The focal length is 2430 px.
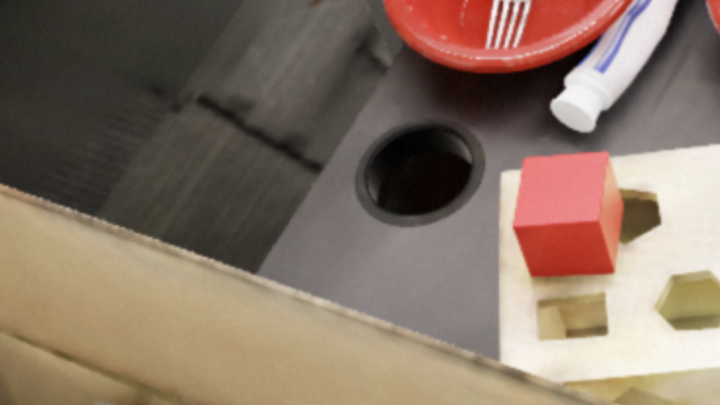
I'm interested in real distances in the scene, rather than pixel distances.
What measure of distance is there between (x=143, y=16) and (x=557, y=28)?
1.204 m

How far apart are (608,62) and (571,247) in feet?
0.908

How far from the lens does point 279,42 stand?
2661 millimetres

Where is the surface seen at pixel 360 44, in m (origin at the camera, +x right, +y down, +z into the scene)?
(0.000, -0.171, 2.628)

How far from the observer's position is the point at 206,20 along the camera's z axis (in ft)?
8.888

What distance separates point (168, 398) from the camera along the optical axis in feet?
3.819

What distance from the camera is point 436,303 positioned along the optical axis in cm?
149.4

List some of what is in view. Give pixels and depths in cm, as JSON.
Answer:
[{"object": "red block", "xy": [571, 208], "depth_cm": 127.1}, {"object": "red bowl", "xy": [425, 2], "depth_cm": 160.2}]

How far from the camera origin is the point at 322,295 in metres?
1.521

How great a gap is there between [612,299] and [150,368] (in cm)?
27.1

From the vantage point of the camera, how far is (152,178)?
8.502 ft

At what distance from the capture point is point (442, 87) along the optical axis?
62.82 inches

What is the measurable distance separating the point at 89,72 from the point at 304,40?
0.250 meters

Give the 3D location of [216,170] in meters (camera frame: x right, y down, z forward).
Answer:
(-0.153, -0.033, 2.575)

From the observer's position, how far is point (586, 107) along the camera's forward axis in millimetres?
1519
